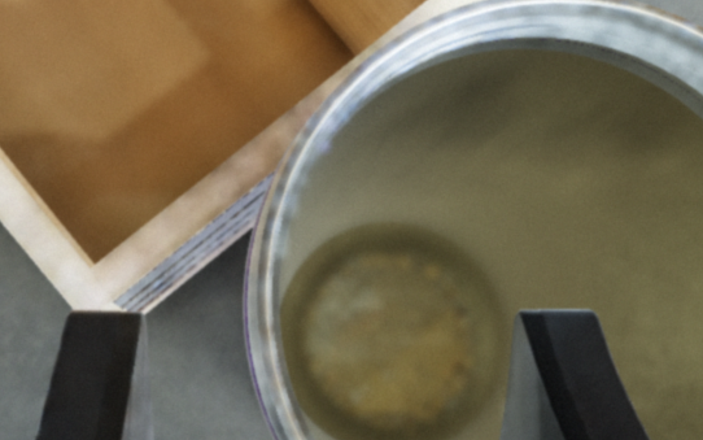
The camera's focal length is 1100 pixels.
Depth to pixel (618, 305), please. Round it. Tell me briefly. Pixel (618, 305) is at a depth of 0.22 m.
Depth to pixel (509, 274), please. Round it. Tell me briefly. Pixel (509, 274) is at a depth of 0.27 m.
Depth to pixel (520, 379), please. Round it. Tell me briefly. Pixel (520, 379) is at a depth of 0.10 m.
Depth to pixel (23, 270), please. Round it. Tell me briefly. Pixel (23, 270) is at a depth of 0.29 m.
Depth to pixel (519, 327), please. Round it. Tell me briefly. Pixel (519, 327) is at a depth of 0.10 m.
